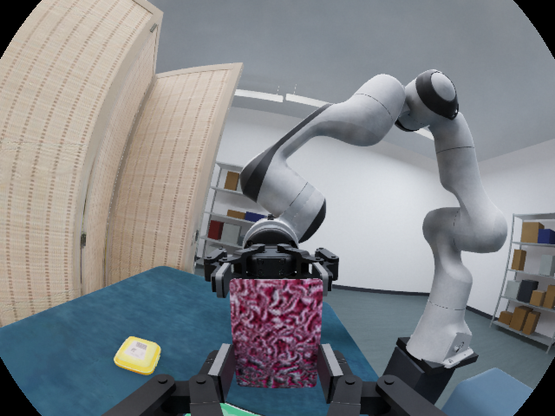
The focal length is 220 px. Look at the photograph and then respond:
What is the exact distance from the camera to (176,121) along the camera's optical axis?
0.85m

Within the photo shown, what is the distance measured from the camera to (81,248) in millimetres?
437

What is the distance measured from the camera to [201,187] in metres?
0.81

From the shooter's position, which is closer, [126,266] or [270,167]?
[270,167]

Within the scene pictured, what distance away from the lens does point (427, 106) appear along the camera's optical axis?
0.34 metres

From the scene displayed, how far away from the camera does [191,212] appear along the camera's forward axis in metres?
0.82

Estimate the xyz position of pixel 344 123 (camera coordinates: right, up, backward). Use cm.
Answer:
(12.7, 16.0, -37.5)

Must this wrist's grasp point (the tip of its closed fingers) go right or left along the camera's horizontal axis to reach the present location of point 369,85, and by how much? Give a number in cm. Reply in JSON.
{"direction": "right", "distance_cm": 19.4}

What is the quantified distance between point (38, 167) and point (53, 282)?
1.047 feet

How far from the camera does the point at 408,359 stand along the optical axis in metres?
0.38

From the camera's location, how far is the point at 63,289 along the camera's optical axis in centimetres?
37.7

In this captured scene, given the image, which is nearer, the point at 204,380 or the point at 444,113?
the point at 204,380

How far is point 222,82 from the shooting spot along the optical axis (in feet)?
2.72

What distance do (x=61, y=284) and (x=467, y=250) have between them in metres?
1.07

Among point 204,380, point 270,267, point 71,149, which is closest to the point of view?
point 204,380

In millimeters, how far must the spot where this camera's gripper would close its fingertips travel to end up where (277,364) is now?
7

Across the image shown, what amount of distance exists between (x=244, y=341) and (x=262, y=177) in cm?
29.2

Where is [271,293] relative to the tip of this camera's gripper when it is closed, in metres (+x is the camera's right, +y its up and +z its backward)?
(-0.002, 0.046, -0.008)

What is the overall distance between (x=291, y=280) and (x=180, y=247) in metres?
0.81

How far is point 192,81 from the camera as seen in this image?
86.2 cm

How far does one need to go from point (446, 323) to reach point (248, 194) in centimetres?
53.6

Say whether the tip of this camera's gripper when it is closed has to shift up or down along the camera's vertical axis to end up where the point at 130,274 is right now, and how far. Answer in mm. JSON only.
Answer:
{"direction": "down", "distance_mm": 216}

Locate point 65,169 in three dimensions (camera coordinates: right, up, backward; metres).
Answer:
(-0.573, 0.104, -0.380)

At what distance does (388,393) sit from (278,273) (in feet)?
0.56

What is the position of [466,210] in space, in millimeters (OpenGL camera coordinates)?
(417, -5, -349)

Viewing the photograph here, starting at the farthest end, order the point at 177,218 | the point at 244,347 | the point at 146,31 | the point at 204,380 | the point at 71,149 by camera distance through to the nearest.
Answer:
the point at 177,218 > the point at 146,31 > the point at 71,149 > the point at 244,347 > the point at 204,380
